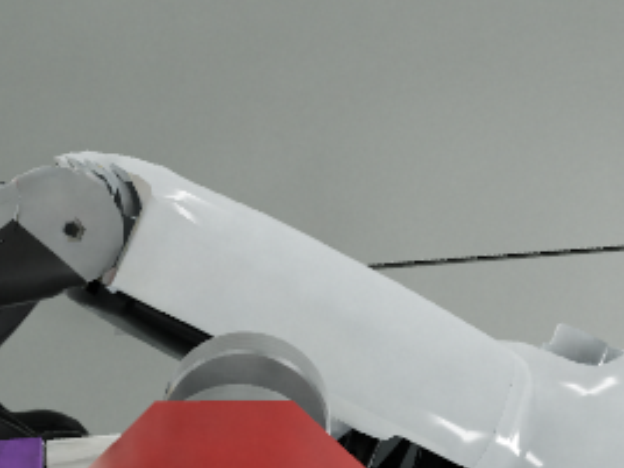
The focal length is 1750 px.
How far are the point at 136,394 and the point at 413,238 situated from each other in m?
0.378

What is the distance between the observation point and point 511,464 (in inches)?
12.99

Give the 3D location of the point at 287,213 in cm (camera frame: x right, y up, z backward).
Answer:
(-2.9, 2.5, -206.2)

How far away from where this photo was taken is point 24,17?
6.505 ft

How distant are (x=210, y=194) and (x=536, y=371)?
3.18 inches

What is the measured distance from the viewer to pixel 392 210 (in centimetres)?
208.1

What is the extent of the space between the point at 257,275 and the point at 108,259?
0.084ft

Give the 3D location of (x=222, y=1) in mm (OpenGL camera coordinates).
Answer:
(-103, 269, -2014)

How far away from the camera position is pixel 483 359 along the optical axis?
318 millimetres

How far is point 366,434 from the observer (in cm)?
32.4

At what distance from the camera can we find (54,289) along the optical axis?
0.289m

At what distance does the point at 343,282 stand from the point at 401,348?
0.052 ft

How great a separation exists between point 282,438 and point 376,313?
0.651 ft

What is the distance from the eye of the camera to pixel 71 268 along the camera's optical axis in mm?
288

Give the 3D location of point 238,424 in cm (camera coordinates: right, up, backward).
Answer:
(-0.5, -1.2, -11.1)

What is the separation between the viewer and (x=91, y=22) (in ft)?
6.546

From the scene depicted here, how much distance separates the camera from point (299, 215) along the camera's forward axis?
2.065 m
